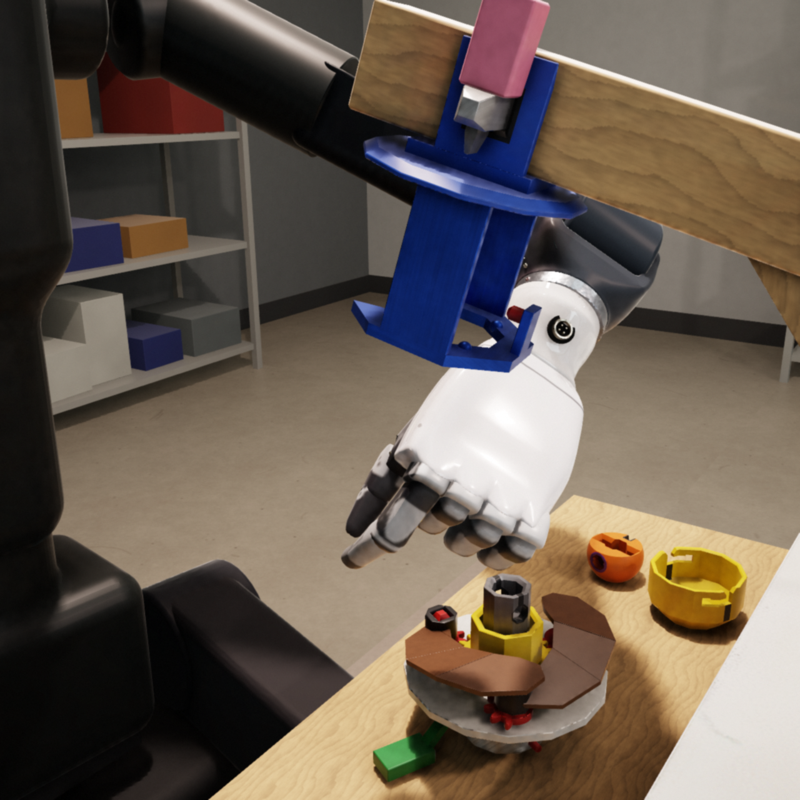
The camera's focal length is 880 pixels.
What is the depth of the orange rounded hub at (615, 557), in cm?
73.9
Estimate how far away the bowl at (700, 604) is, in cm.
65.1
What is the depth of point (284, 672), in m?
0.81
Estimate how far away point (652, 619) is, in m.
0.69
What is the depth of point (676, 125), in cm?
24.2
